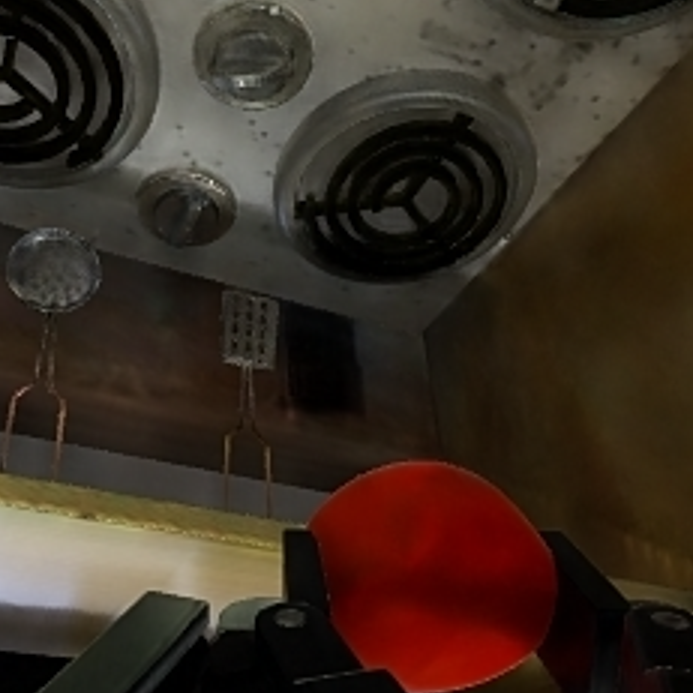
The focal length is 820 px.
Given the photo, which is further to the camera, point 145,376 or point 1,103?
point 145,376

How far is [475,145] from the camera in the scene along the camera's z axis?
416 mm

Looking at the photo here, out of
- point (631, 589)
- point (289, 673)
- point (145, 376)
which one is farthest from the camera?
point (145, 376)

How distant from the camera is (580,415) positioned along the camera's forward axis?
1.324ft

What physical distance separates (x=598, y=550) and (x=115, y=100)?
0.960 ft

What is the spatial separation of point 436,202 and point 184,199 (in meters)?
0.13

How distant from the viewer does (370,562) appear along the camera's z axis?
0.461 ft

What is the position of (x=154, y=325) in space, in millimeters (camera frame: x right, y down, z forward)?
(-109, -11, 460)

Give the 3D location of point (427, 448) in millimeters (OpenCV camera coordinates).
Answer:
(48, 64, 506)

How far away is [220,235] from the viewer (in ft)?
1.52

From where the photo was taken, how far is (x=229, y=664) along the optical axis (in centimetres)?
11.4

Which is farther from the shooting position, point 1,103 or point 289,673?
point 1,103

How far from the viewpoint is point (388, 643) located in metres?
0.14

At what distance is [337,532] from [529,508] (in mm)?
286

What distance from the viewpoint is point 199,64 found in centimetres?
38.0

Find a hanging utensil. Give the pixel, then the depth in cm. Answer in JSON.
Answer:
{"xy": [46, 253], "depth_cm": 37.8}

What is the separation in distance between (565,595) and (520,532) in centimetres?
1.3

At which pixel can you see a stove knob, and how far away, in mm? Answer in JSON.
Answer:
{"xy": [247, 58], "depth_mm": 374}

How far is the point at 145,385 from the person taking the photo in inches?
17.08

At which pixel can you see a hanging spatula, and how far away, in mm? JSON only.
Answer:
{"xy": [226, 352], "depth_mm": 398}
